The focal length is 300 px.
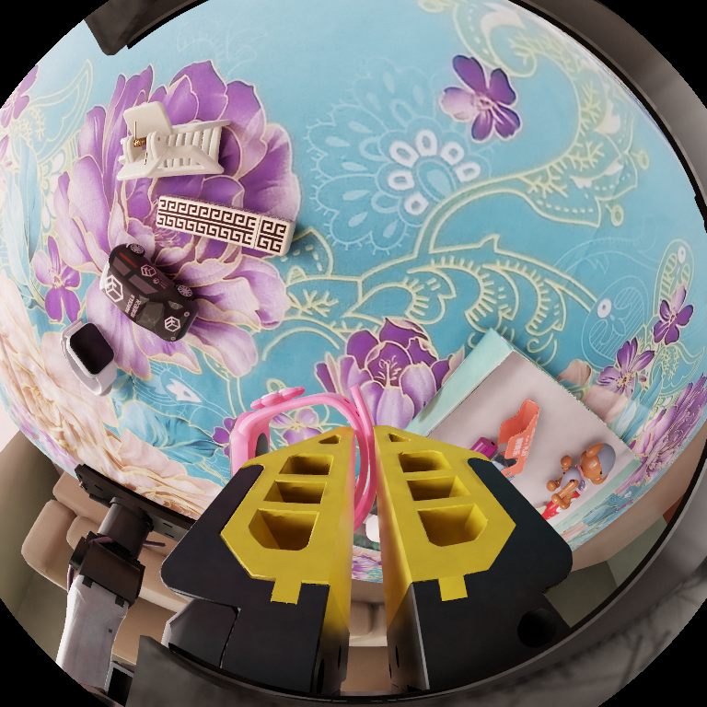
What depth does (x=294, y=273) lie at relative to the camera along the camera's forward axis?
15.8cm

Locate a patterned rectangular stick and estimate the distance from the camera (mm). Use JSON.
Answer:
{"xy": [249, 230], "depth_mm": 134}

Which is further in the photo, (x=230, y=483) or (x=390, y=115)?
(x=390, y=115)

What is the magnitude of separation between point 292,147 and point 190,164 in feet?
0.191

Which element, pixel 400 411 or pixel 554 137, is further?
pixel 400 411

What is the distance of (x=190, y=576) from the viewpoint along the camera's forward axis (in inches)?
1.12

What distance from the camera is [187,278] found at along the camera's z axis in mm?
161

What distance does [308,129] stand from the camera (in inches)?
4.57

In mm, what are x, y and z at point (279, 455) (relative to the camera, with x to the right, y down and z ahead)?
(-18, 25, 69)

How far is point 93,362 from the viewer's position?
0.159 meters

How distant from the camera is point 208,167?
0.116m

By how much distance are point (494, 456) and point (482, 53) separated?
28.0 cm

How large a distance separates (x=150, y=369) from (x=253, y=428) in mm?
159

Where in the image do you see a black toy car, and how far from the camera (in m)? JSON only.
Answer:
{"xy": [131, 294], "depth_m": 0.131}

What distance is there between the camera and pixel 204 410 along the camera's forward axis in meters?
0.206

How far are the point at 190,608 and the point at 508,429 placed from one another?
0.235 metres

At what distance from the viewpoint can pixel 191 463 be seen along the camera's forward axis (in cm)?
24.5

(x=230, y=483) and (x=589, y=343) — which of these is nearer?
(x=230, y=483)

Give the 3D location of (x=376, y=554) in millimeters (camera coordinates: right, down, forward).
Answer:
(30, 264, 327)
